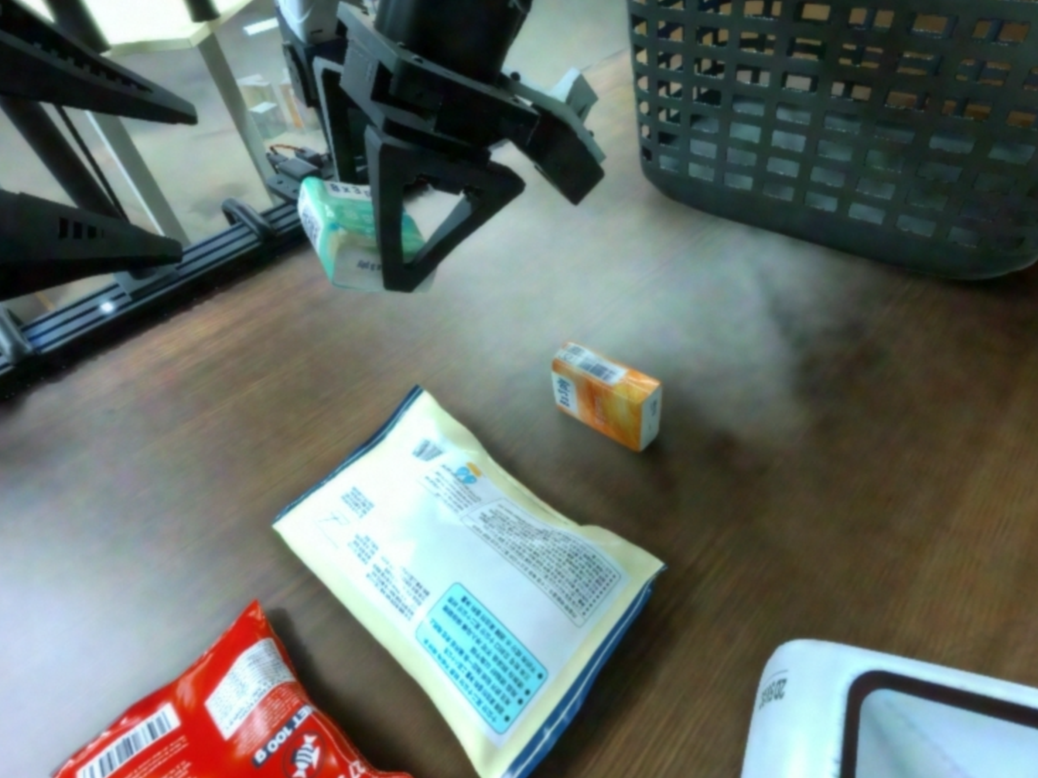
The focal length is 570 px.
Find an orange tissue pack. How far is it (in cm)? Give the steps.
Pixel: (579, 382)
Edge pixels: (551, 368), (658, 422)
Span in the image = √((658 - 551)² + (422 - 368)²) = 120 px
Real span ≈ 7.8 cm
Distance from the camera = focal length × real span / span in the image = 570 × 7.8 / 120 = 37.0 cm
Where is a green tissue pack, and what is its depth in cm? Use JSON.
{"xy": [344, 214], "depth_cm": 27.9}
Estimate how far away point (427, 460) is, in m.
0.36
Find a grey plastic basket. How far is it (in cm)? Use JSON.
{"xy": [778, 152], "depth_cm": 46.4}
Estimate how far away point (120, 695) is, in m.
0.30
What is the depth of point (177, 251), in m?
0.26
